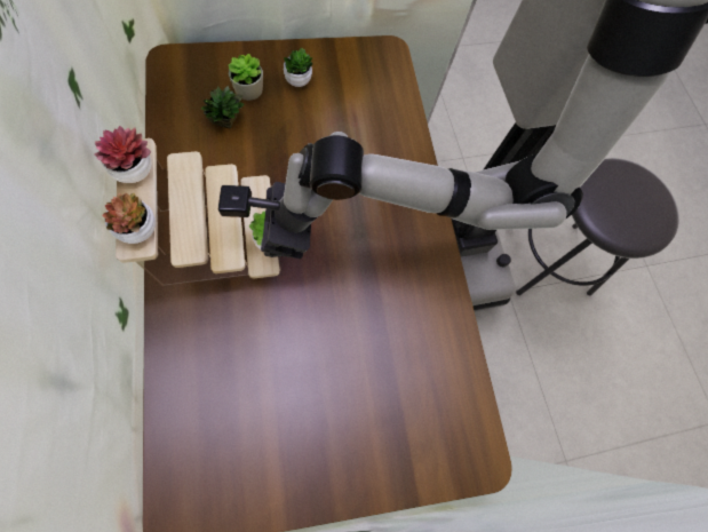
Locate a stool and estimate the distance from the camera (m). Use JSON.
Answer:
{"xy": [615, 221], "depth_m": 1.240}

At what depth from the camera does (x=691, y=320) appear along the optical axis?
1.671m

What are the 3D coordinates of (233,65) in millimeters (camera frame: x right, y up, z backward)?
(-248, 412, -884)

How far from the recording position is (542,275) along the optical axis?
1497 millimetres

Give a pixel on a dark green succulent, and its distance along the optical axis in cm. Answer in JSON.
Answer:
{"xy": [296, 71], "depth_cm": 91.0}

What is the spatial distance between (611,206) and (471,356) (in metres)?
0.783

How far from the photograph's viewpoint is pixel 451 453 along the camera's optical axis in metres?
0.729

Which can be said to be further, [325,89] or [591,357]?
[591,357]

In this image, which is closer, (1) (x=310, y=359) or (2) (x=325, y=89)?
(1) (x=310, y=359)

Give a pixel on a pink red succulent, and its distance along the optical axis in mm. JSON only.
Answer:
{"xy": [125, 153], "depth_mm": 603}

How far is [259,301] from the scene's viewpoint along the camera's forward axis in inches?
30.95

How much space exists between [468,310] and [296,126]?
1.717 feet

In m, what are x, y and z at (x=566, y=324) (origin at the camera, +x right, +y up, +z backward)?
(0.794, -0.218, -1.618)

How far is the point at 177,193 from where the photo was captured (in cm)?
68.5

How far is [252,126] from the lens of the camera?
35.92 inches

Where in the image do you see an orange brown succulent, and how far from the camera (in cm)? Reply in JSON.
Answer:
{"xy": [121, 220], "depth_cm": 56.1}

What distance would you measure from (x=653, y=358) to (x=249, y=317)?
1.559 metres

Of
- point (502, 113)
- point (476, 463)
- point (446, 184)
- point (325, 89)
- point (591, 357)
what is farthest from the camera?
point (502, 113)

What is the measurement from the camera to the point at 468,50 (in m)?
2.037

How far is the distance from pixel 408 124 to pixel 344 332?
1.594ft

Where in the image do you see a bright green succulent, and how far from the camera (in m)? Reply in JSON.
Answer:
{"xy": [244, 81], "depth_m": 0.896}

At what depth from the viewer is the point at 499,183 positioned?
57.4 cm
